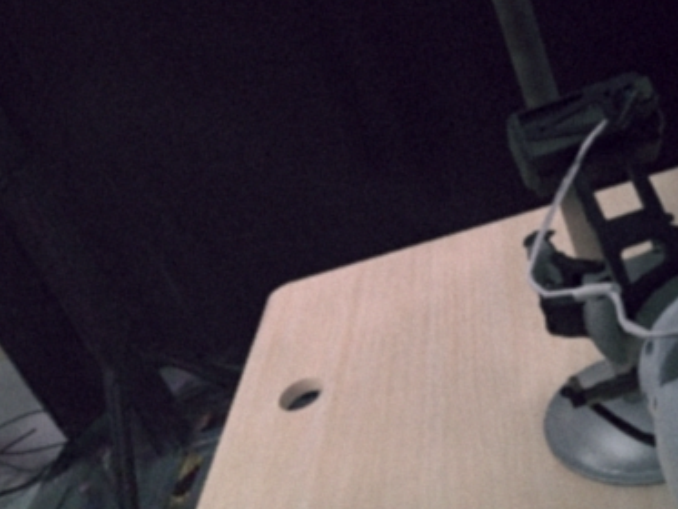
the spot at (x=588, y=208) vs the spot at (x=398, y=333), which is further away
(A) the spot at (x=398, y=333) (B) the spot at (x=588, y=208)
A
Determine whether the spot at (x=608, y=329) is positioned farther from the camera than the spot at (x=500, y=246).
(A) No (B) Yes
A
What distance is the spot at (x=428, y=251) from the camera at?
(A) 8.8 inches (B) 39.8 inches (C) 18.7 inches
B
what's the real distance the spot at (x=398, y=333) to the spot at (x=588, y=208)
(A) 2.7 inches (B) 10.2 inches (C) 19.9 inches (D) 5.3 inches
C
Tell me how far it is between the spot at (x=435, y=473) and the spot at (x=500, y=246).
(A) 25.8 inches (B) 13.8 inches
B
Which is the closer of the two, the spot at (x=435, y=473) or the spot at (x=262, y=348)?
(A) the spot at (x=262, y=348) (B) the spot at (x=435, y=473)
B
Length of the straight line joining the spot at (x=428, y=251) and the spot at (x=608, y=329)?
(A) 23.3 inches (B) 16.3 inches
A
